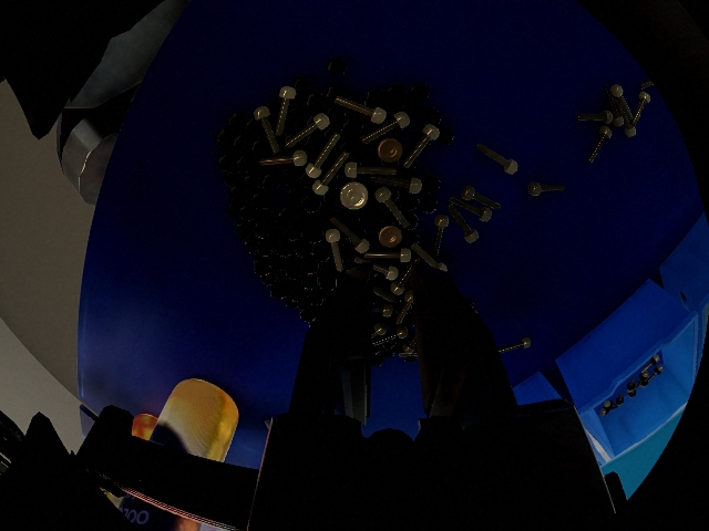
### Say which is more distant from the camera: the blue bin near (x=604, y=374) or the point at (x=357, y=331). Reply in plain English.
I'd go with the blue bin near (x=604, y=374).

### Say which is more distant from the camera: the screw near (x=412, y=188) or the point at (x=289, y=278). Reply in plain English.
I'd go with the point at (x=289, y=278).

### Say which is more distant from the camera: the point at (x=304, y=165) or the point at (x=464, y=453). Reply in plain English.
I'd go with the point at (x=304, y=165).

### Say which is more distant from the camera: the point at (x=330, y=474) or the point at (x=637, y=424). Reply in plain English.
I'd go with the point at (x=637, y=424).

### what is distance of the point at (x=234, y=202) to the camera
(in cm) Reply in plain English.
Maybe 13.0 centimeters.

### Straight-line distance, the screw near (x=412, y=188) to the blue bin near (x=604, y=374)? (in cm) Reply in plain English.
Around 15.3 centimeters.

